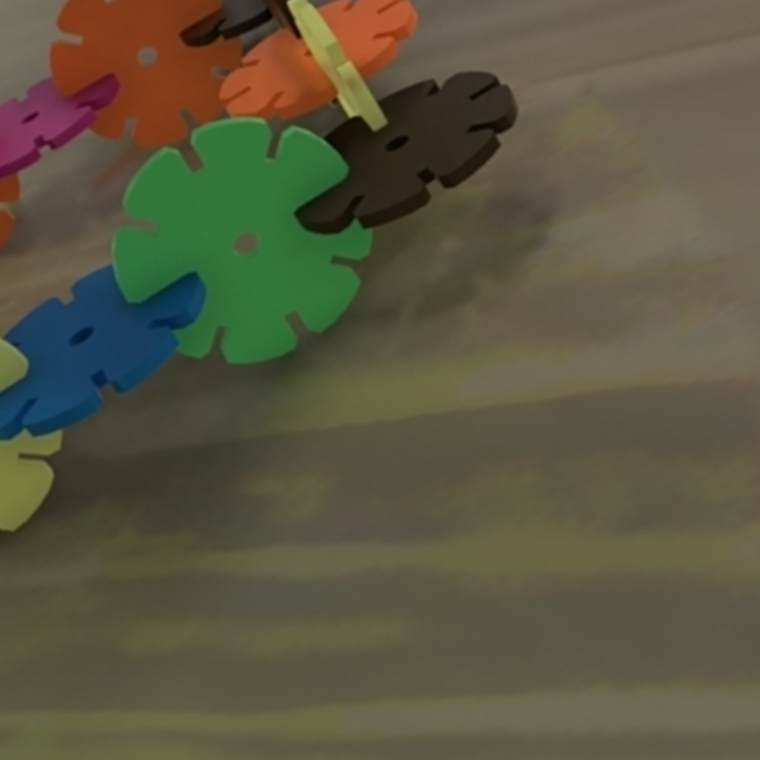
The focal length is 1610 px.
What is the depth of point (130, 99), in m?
0.280
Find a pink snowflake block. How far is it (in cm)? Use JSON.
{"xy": [69, 115], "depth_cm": 26.8}
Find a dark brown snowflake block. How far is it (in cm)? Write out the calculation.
Location: (413, 159)
Edges: (295, 216), (509, 88)
Size in pixels = √((509 − 295)² + (216 − 88)²) = 249 px
Physical size ≈ 3.2 cm
Depth = focal length × physical size / size in pixels = 1610 × 3.2 / 249 = 20.7 cm
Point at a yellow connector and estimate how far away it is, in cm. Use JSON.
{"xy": [326, 45], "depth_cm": 21.1}
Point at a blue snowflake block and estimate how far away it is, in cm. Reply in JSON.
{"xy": [62, 383], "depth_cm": 19.1}
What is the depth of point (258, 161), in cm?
19.9
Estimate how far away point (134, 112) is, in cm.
28.1
